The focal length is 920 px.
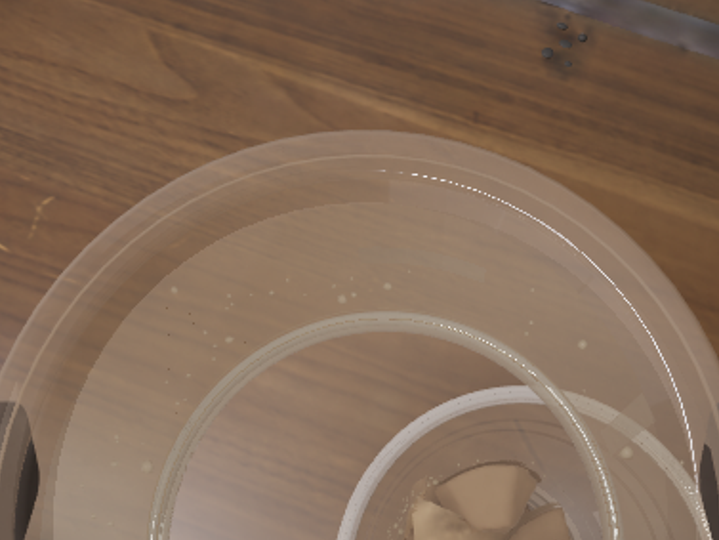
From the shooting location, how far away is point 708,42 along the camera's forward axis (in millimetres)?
398

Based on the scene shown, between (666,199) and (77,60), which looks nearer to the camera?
(666,199)

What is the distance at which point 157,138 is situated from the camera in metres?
0.393

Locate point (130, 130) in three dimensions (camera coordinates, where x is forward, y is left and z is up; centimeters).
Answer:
(39.4, 9.7, 5.9)

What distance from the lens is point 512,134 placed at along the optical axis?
38.9cm

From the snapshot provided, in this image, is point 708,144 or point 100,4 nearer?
point 708,144

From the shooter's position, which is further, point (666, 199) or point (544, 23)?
point (544, 23)

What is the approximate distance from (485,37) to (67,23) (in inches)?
7.21

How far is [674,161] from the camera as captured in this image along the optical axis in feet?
1.256

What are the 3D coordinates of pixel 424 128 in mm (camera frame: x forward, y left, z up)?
(390, -28, 60)

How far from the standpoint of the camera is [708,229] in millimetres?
374

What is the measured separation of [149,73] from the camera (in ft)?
1.318

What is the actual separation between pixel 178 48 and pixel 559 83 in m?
0.166

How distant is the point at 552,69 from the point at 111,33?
0.193 metres

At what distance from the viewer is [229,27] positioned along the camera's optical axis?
407mm

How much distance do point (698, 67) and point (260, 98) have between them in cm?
19.0

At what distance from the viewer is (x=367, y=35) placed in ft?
1.326

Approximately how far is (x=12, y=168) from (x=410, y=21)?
7.11 inches

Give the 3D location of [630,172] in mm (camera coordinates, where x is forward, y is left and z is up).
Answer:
(382, -113, 41)

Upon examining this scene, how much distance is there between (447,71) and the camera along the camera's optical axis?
0.398m
